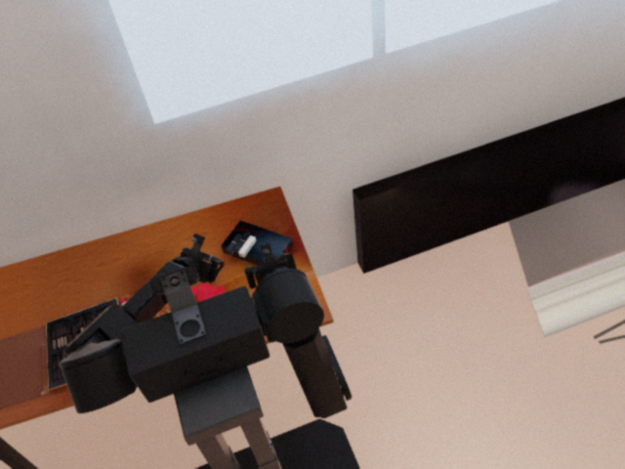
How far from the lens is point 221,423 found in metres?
1.189

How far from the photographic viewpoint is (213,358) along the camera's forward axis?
3.928 ft

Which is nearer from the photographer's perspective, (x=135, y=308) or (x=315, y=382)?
(x=315, y=382)

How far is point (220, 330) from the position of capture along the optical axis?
1.186 meters

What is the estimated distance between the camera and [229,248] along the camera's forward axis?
1961mm

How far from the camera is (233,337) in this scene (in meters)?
1.173

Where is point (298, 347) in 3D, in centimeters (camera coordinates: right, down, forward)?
(-3.0, 23.8, 129.8)

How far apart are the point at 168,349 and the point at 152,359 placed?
33 mm

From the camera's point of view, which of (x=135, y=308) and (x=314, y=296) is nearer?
(x=314, y=296)

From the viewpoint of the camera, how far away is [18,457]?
206.1cm

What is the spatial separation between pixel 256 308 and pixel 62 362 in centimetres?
38.1

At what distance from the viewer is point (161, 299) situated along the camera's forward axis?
167.0cm

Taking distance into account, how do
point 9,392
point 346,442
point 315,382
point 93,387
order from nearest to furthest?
point 93,387, point 315,382, point 9,392, point 346,442

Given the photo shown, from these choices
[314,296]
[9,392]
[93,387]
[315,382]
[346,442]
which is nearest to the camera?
[93,387]

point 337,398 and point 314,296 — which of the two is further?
point 337,398

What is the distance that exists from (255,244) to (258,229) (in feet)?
0.219

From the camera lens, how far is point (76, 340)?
1.505 meters

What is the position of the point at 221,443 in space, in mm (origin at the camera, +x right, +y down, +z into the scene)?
(-194, 443, 1307)

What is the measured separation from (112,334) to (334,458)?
904 millimetres

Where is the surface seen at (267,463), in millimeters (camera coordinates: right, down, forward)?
(-104, 526, 1414)

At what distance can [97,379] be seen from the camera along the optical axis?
3.794ft

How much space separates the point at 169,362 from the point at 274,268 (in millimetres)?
615

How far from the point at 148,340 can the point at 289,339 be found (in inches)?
11.08
